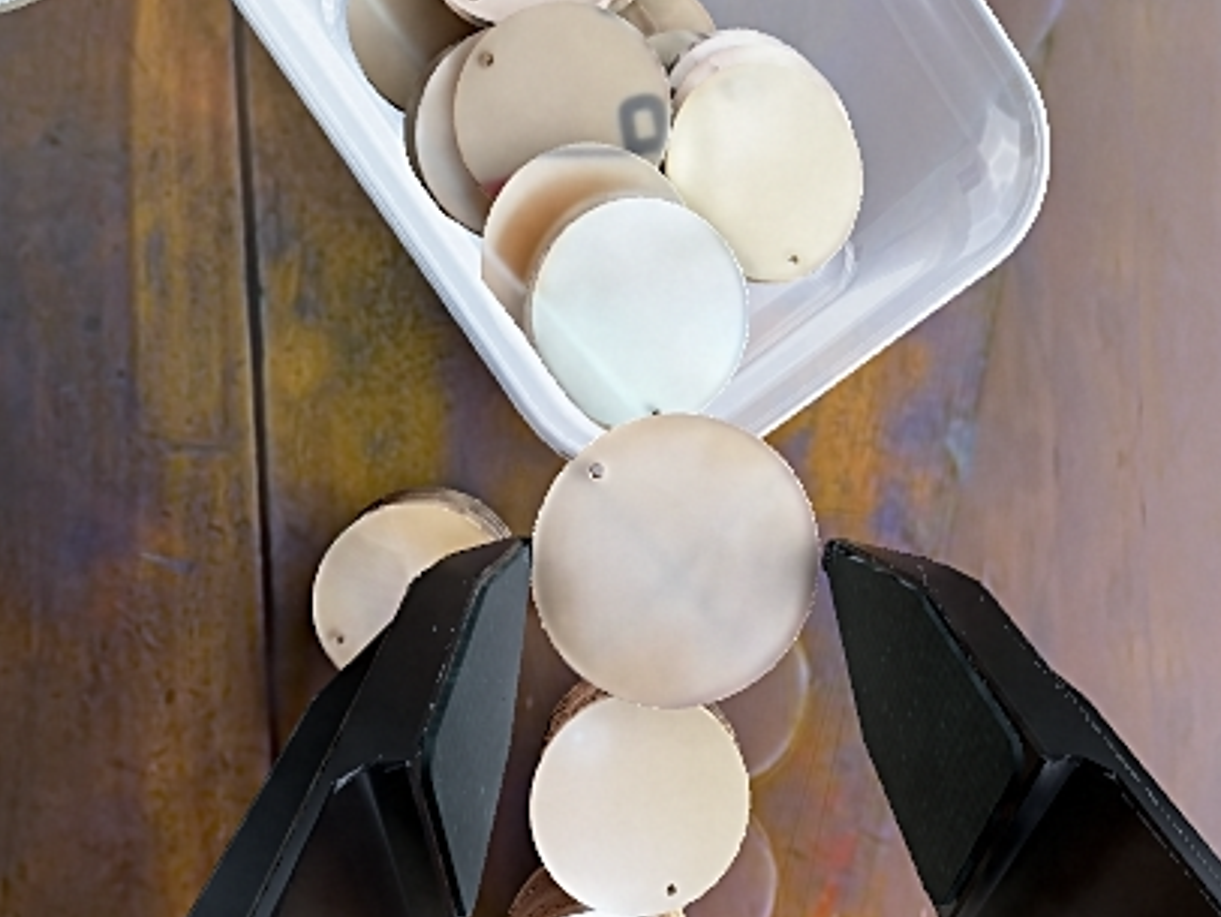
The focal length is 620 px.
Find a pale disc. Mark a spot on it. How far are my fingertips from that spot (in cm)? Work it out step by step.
Where the fingertips would meet: at (681, 550), depth ≈ 10.2 cm
Pale disc: at (651, 278), depth ≈ 13.6 cm
Ahead = object depth - fingertip depth = 13.6 - 10.2 = 3.4 cm
Right of the fingertips ≈ -0.5 cm
Down from the fingertips ≈ -5.9 cm
Total distance = sqrt(ahead^2 + right^2 + down^2) = sqrt(3.4^2 + (-0.5)^2 + (-5.9)^2) = 6.8 cm
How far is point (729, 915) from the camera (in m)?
0.173
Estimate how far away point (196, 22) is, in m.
0.161
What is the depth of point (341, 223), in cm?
16.4
